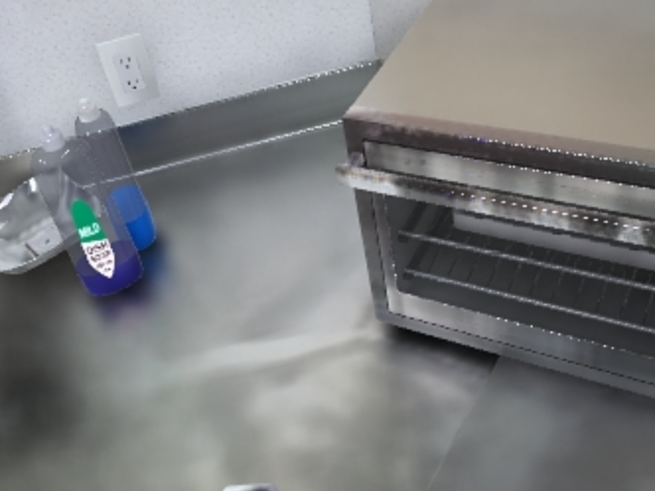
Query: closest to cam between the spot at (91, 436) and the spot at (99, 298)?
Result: spot at (91, 436)
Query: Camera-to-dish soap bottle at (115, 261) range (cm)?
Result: 116.1
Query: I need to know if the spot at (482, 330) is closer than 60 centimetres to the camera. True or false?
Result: False.
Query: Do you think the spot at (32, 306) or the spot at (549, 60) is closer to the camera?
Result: spot at (549, 60)
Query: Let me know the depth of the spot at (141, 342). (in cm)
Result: 112.3
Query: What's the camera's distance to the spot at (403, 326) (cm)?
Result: 105.1
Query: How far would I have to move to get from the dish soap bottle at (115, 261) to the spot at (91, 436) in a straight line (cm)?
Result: 25.1
